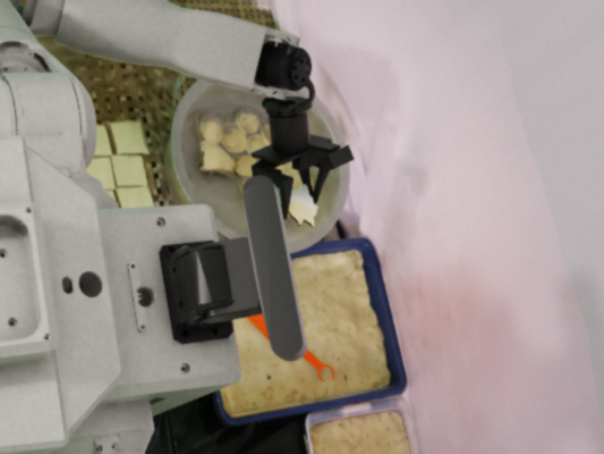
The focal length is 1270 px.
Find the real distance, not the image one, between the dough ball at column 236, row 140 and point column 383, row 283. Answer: Roughly 35 cm
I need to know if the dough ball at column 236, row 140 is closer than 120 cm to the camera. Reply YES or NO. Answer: NO
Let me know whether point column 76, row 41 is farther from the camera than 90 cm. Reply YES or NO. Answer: YES
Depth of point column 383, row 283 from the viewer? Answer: Roughly 218 cm
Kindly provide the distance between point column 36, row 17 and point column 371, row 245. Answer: Roughly 76 cm
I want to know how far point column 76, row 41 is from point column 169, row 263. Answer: Roughly 58 cm
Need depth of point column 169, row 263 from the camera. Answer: Roughly 122 cm
